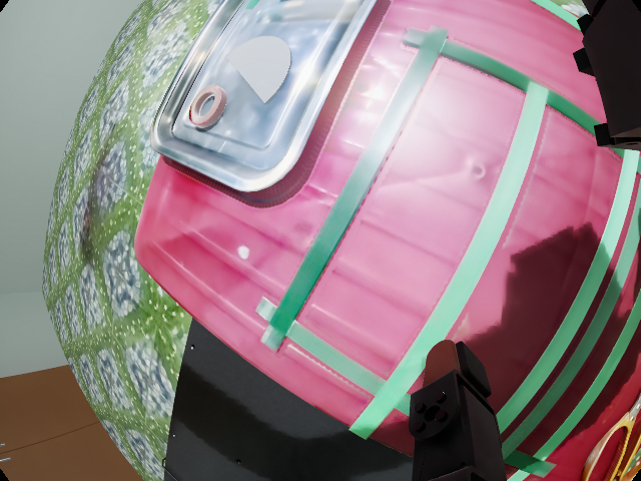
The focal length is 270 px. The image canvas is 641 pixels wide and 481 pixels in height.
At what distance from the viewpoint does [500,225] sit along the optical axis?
0.468ft

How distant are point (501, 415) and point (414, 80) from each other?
0.808 ft

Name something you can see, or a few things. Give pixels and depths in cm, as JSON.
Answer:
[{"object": "small tape roll", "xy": [220, 103], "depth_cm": 21.8}, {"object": "steel tray", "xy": [277, 136], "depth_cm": 20.2}, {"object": "grey half disc", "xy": [260, 71], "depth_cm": 21.0}]

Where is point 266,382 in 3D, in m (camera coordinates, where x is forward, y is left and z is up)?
(0.295, 0.065, -0.173)

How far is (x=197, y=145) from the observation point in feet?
0.78

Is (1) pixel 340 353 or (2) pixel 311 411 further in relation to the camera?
(2) pixel 311 411

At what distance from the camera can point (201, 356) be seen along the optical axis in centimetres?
33.6

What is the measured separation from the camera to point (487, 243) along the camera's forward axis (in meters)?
0.15

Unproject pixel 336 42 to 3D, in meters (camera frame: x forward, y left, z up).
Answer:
(0.188, -0.013, 0.168)

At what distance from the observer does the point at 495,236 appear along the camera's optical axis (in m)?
0.14

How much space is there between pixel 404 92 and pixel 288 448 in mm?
409

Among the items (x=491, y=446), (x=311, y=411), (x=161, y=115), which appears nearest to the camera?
(x=491, y=446)

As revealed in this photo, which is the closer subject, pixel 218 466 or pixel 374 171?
pixel 374 171

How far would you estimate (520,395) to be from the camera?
0.13 m

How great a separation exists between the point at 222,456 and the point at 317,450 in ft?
0.63

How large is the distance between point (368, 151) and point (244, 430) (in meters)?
0.38

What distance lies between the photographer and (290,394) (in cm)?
28.3

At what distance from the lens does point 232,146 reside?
219mm
